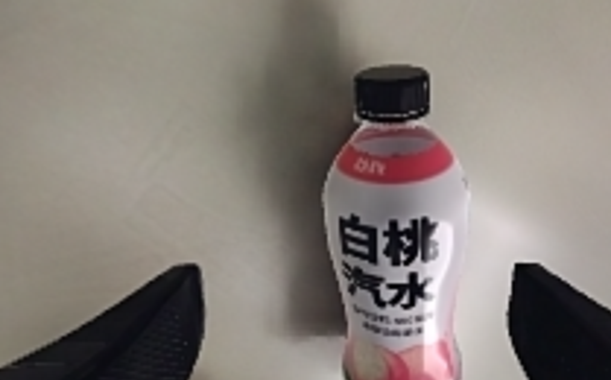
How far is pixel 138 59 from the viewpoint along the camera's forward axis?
17.2cm

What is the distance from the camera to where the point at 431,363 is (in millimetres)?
219

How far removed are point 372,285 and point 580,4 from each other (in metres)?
0.23

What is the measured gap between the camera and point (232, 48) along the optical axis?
0.603 feet

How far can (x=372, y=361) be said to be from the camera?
22.4 cm

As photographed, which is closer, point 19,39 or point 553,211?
point 19,39

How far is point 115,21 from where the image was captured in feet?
0.54

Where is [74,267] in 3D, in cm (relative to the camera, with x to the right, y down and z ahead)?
(-8.7, 2.9, 19.4)

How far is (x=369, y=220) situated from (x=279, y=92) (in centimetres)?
7.0

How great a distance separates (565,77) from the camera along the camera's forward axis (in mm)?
277

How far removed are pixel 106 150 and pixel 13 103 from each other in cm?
3.2

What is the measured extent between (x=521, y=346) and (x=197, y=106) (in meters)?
0.14

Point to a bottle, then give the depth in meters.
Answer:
[384, 238], 0.179 meters

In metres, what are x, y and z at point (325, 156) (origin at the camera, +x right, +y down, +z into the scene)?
(0.013, -0.018, 0.222)

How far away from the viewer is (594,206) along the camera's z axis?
351 millimetres

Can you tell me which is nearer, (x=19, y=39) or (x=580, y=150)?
(x=19, y=39)

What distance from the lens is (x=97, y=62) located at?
6.60 inches
